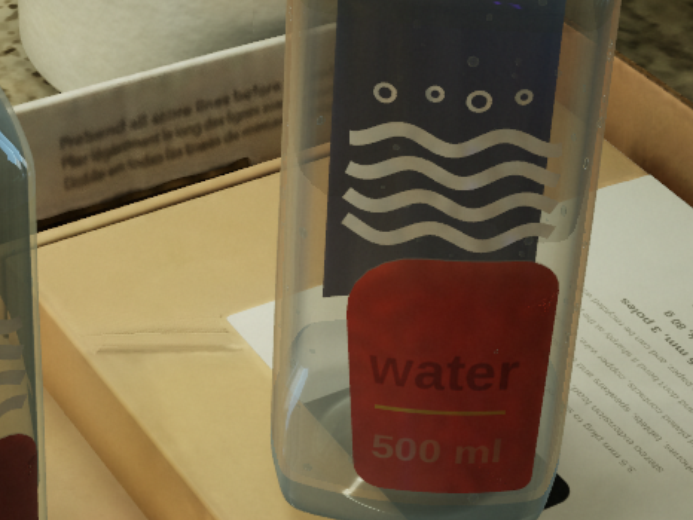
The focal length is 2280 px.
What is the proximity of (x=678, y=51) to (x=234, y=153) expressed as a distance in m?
0.16

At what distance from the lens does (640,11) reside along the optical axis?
28.52 inches

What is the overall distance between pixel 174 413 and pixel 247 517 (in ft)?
0.12

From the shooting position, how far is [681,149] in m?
0.60

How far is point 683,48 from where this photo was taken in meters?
0.71

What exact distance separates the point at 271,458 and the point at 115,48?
0.601ft

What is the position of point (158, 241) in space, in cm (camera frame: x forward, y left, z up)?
(55.8, 4.6, 0.5)

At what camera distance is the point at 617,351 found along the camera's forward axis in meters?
0.53

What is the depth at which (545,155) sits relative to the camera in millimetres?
419

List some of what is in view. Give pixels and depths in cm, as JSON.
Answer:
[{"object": "water bottle", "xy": [406, 339], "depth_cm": 44.3}]

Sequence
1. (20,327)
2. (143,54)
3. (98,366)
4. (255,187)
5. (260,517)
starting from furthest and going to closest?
(143,54)
(255,187)
(98,366)
(260,517)
(20,327)

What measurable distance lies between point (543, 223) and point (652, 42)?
0.29m

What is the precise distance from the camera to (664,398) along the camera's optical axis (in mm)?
517

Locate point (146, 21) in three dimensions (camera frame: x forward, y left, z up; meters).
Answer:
(0.630, 0.055, 0.066)

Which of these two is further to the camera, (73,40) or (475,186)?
(73,40)

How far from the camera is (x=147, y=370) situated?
51.7 centimetres

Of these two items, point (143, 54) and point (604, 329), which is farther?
point (143, 54)

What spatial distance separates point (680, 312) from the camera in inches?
21.38
